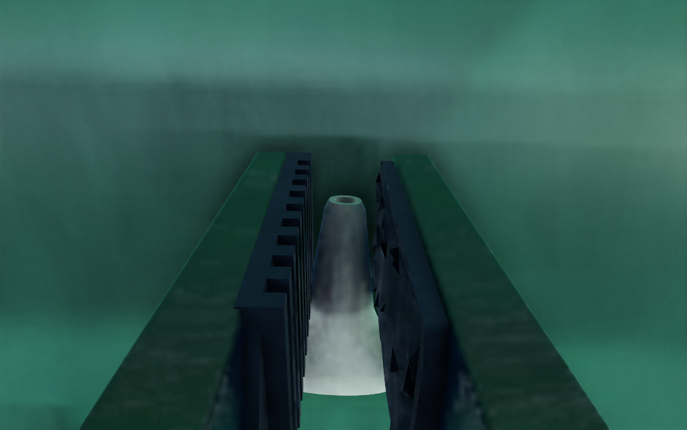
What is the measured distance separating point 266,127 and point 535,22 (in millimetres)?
50

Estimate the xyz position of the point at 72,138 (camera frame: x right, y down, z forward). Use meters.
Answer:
(-0.050, -0.014, 0.081)

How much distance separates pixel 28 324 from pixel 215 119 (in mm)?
61

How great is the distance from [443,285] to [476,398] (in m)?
0.012

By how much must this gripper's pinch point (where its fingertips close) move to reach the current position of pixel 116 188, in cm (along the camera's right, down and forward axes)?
(-4.3, -0.6, 0.8)

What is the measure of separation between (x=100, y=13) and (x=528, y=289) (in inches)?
3.73

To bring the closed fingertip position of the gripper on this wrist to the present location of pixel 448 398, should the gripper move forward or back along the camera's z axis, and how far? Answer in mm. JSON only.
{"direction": "back", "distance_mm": 42}

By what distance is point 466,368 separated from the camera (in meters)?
0.030

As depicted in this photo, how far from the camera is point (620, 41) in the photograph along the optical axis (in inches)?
3.00

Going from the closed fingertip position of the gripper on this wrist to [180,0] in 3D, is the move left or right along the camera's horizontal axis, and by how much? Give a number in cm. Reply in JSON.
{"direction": "left", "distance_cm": 2.7}

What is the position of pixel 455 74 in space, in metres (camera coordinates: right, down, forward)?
(0.020, -0.025, 0.078)

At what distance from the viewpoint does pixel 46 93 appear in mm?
79

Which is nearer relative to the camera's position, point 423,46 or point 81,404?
point 423,46

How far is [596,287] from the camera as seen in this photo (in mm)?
91

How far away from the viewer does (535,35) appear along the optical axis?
0.249 ft

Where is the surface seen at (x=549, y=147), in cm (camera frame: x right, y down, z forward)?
(3.8, -1.2, 8.2)

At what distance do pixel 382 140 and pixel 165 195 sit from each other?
43 mm

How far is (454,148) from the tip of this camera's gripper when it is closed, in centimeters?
2.5

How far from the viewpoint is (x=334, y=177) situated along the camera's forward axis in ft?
0.274

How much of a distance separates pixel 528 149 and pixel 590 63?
0.018 meters

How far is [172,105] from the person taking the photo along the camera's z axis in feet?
0.260

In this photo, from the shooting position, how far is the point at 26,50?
3.01 inches

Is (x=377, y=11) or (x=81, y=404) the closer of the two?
(x=377, y=11)

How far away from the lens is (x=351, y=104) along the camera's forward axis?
7.9 centimetres
